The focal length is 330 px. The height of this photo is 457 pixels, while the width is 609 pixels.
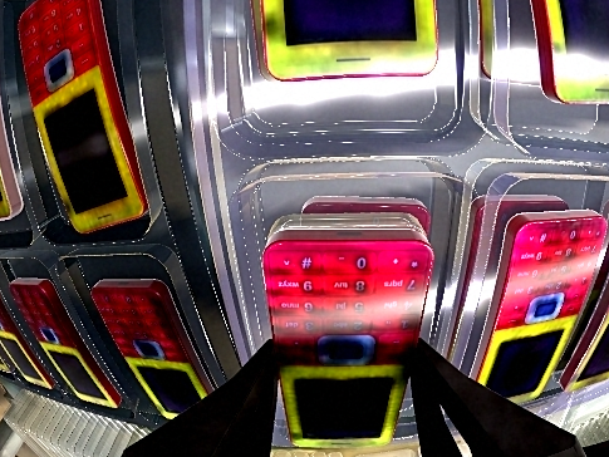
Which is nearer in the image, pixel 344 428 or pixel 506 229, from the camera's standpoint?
pixel 506 229

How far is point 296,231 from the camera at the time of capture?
0.324 ft

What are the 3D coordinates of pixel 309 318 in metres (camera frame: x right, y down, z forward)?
(0.001, 0.029, 0.104)

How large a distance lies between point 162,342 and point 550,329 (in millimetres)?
203

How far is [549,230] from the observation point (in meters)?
0.100

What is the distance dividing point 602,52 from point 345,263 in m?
0.121

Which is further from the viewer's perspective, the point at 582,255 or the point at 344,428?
the point at 344,428

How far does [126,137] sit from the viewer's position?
123mm

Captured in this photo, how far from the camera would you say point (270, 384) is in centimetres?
10.9

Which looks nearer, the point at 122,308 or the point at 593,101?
the point at 593,101

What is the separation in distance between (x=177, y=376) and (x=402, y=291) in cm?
15.3

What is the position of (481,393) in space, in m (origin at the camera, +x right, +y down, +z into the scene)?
(0.045, 0.044, 0.069)

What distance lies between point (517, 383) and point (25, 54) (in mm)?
306

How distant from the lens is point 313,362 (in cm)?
11.3

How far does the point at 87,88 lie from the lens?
0.111 meters

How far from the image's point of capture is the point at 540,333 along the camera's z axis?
12.1 centimetres

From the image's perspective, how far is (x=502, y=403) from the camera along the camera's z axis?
0.205ft

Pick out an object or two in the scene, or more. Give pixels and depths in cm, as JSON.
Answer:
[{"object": "red phone", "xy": [372, 318], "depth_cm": 10.3}]
